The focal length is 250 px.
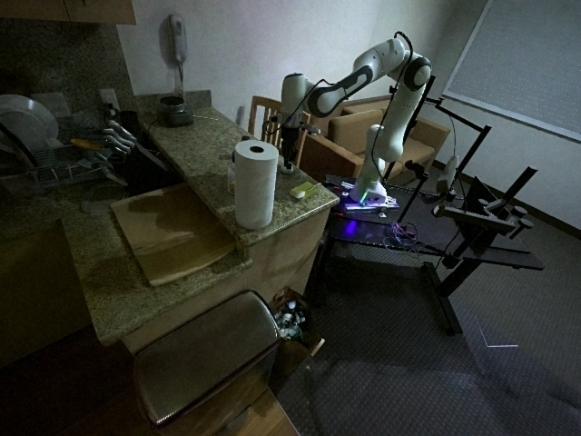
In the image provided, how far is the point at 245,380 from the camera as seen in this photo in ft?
3.11

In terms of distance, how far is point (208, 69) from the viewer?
62.78 inches

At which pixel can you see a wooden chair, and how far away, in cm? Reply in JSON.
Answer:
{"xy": [256, 101], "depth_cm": 182.3}

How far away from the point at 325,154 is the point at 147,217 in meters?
1.56

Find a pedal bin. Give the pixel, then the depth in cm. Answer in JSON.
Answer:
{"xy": [230, 336], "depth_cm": 92.4}

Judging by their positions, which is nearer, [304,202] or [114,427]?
[304,202]

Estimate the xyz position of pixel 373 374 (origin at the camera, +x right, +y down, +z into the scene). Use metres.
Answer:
(0.495, 0.934, 1.505)

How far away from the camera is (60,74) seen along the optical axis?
3.845ft

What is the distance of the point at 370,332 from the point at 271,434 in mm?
832

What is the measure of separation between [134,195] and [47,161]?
501 millimetres

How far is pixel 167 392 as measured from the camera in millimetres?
776

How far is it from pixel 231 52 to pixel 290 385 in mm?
2045

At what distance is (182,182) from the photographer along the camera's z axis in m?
1.23

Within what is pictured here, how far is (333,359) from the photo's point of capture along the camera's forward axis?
5.051 ft

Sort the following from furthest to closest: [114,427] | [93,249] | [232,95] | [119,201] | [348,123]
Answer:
[348,123], [232,95], [114,427], [119,201], [93,249]

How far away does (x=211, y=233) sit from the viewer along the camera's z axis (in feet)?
3.25

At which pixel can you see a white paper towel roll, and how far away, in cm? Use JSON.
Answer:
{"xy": [262, 168], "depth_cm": 74.6}

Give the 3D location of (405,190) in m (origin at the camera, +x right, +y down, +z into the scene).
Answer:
(0.763, -0.184, 1.679)

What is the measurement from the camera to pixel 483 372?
1.60m

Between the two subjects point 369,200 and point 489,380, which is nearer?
point 369,200
